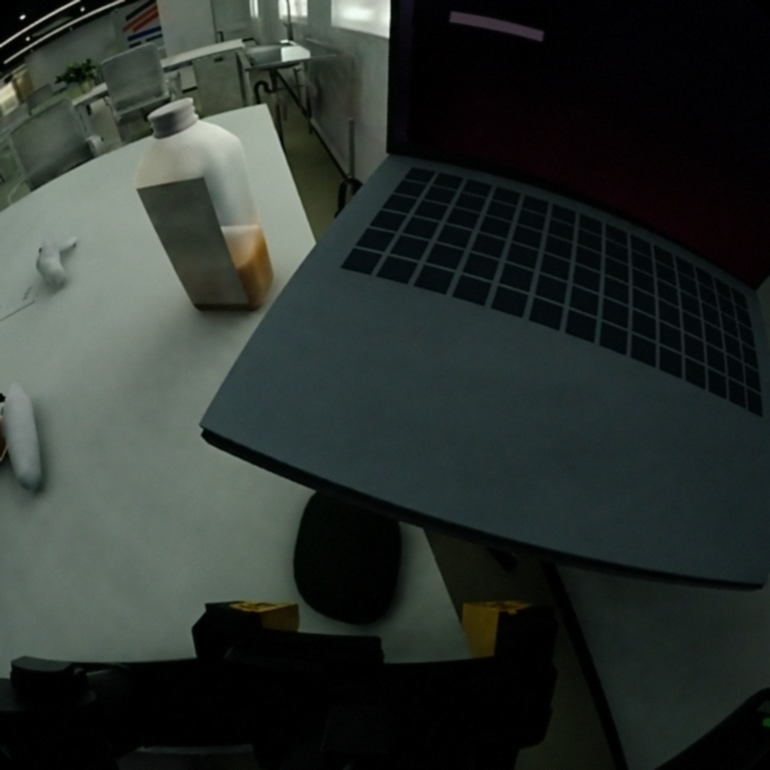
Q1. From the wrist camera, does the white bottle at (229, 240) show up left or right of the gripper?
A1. left

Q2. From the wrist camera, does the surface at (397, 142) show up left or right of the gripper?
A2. right

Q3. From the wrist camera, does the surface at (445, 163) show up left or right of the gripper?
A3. right

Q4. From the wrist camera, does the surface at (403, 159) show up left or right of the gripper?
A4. right

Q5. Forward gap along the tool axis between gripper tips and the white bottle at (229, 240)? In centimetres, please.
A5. 6.0 centimetres

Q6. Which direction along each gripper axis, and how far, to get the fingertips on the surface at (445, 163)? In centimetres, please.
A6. right by 4.6 centimetres, up by 29.9 centimetres and forward by 1.1 centimetres

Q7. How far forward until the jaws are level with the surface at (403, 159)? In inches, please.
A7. 0.5 inches

